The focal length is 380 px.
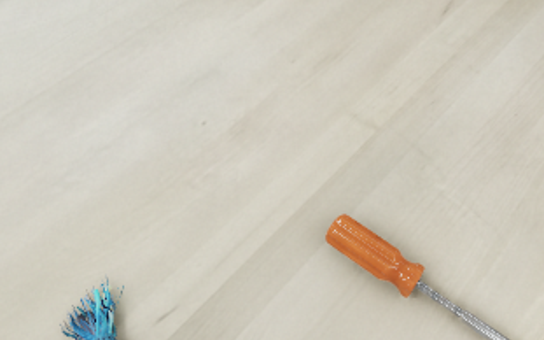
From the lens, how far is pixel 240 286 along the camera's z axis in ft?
1.18

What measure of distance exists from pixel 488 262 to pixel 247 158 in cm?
25.7

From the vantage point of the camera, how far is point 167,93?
492 mm

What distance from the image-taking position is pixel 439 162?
1.164 ft

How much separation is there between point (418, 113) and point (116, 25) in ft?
1.37

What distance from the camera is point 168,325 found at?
1.197 ft

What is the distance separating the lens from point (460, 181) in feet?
1.11

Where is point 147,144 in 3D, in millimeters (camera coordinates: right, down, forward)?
(-119, -30, 463)

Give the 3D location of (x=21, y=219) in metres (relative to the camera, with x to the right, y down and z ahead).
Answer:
(-0.222, 0.044, 0.458)

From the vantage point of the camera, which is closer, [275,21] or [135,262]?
[135,262]

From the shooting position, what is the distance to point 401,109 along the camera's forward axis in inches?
15.55

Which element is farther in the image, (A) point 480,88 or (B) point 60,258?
(B) point 60,258

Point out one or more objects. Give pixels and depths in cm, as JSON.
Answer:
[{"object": "orange screwdriver", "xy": [401, 270], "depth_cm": 29.7}]

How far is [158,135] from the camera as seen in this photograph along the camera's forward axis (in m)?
0.47

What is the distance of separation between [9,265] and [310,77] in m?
0.33

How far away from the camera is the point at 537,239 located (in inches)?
11.59

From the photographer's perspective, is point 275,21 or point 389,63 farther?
point 275,21

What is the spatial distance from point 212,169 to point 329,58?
7.27 inches
